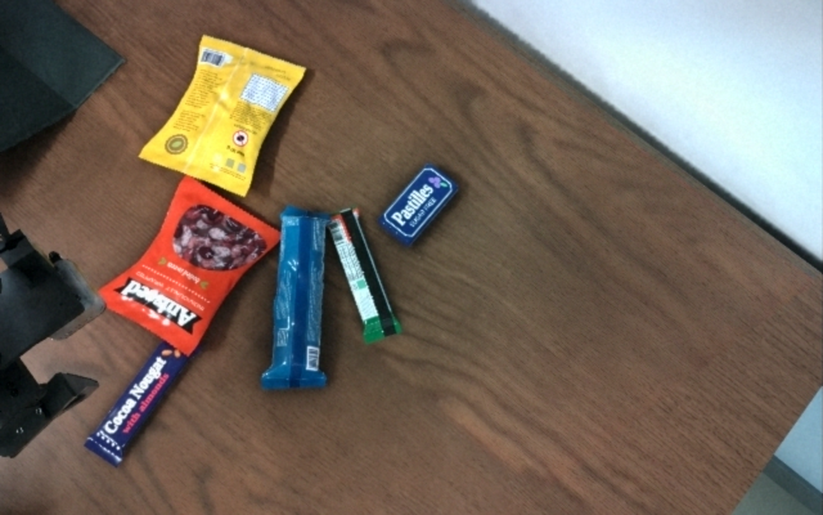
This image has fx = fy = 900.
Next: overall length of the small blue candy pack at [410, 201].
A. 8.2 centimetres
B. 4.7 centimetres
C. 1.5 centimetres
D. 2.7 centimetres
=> A
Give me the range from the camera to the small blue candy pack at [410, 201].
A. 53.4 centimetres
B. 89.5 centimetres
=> B
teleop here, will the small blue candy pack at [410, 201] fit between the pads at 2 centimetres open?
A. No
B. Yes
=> A
